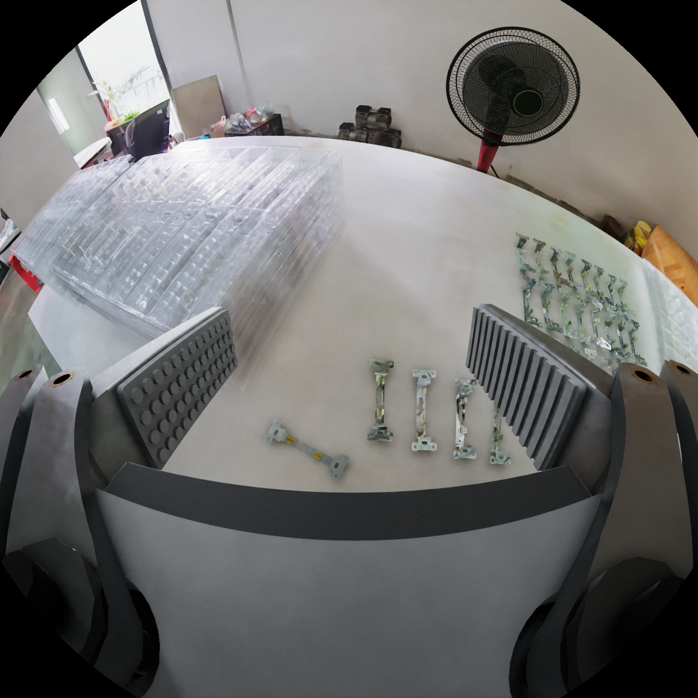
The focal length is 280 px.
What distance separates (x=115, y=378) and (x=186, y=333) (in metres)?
0.027

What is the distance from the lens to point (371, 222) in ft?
1.631

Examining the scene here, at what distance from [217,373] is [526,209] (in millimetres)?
736

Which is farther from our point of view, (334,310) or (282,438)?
(334,310)

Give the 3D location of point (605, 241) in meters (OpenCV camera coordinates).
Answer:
(0.698, -0.293, 0.497)

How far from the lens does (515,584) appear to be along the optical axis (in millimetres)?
13

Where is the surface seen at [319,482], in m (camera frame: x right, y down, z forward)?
(-0.036, 0.164, 0.317)

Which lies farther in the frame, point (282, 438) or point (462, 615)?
point (282, 438)

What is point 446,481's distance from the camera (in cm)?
31.0

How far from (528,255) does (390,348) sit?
14.28 inches

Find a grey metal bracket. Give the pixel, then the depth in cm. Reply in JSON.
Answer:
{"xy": [338, 471], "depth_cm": 30.1}

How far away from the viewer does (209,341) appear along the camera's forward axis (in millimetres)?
77

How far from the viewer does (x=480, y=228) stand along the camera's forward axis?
490 mm

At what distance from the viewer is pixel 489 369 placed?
7.5cm

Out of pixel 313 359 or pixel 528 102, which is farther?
pixel 528 102

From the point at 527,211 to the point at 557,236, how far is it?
0.094 m

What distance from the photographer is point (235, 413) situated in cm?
35.6

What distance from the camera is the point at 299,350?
1.283 feet
